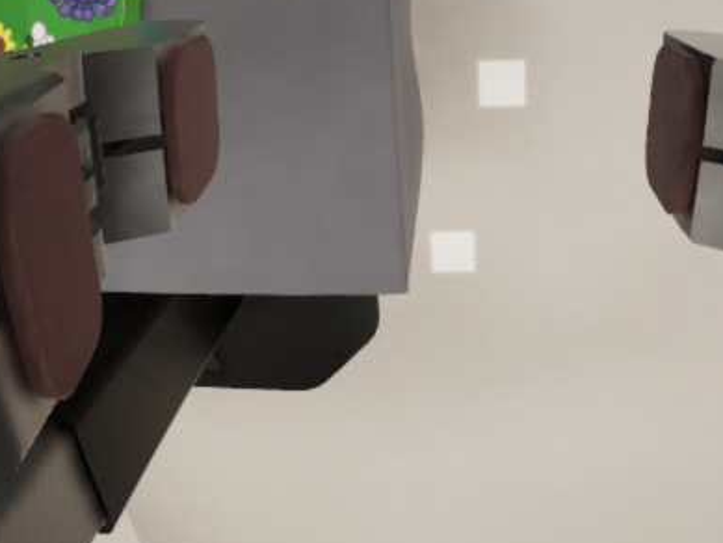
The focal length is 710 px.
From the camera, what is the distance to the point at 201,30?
5.42 inches

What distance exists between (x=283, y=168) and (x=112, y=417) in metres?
0.305

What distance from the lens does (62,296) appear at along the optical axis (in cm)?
7.4

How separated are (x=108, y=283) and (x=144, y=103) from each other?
0.486 meters

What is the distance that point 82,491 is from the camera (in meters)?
0.579

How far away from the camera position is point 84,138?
0.328 ft

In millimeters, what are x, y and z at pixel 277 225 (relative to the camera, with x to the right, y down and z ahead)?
(-62, -33, 518)

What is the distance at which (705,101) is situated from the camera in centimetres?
10.4

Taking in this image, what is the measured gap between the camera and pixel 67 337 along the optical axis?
0.246ft

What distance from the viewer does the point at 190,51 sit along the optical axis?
0.122 m

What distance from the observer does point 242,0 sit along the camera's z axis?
450 millimetres

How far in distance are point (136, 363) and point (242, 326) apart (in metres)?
0.434

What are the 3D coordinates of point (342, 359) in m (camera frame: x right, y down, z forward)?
(-0.030, 0.140, 1.116)

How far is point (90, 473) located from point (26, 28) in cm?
37.3

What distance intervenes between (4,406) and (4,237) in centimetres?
1.6

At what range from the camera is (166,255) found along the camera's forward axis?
0.544 metres

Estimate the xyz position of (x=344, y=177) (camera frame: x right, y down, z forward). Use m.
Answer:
(-0.012, -0.066, 0.495)
